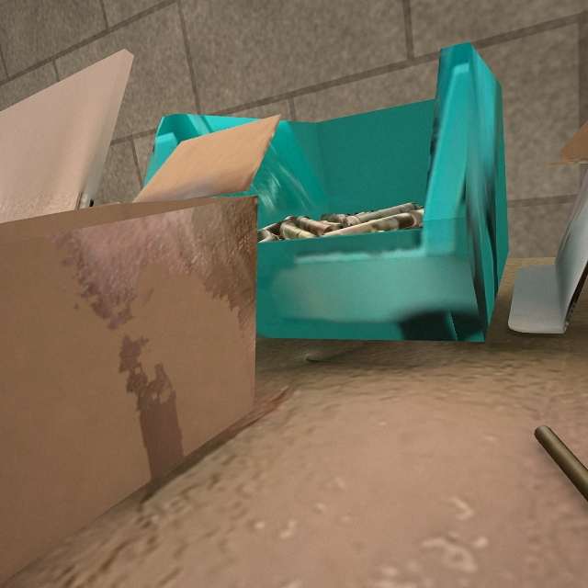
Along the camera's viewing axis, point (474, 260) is 191 mm out.
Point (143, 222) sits 135 mm from the camera.
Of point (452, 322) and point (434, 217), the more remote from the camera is point (452, 322).
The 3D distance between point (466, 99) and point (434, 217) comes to 50 mm.
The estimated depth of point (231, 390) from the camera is 173 mm.
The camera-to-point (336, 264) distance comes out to 197 mm.
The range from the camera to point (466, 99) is 186 mm.
